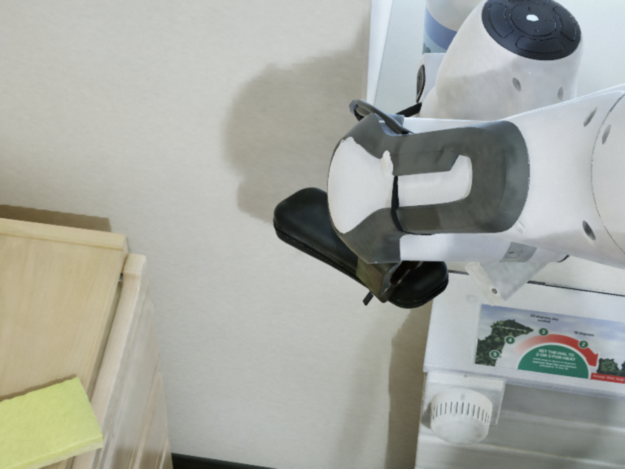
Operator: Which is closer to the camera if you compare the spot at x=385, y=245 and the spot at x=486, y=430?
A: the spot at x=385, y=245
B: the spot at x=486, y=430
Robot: A: the spot at x=385, y=245
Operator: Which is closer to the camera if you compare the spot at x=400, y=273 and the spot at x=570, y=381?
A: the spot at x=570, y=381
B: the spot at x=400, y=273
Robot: B: the spot at x=400, y=273
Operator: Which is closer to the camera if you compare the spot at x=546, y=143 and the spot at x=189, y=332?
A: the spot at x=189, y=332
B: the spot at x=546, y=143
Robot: B: the spot at x=546, y=143
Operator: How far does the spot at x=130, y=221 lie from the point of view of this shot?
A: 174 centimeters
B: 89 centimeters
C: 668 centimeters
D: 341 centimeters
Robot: A: 174 centimeters
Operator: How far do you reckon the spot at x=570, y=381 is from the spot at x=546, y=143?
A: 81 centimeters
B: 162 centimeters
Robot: A: 81 centimeters
